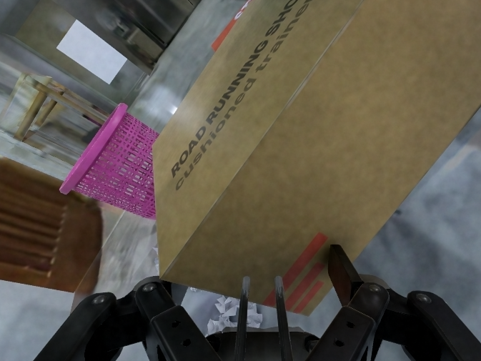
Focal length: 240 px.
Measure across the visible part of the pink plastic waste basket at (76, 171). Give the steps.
Physical size ≈ 27.9 cm
Edge pixels: (107, 203), (133, 117)
Apparent size = √((133 − 107)² + (203 − 117)²) = 90 px
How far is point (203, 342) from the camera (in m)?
0.076
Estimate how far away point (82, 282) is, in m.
1.215
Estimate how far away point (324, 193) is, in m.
0.129
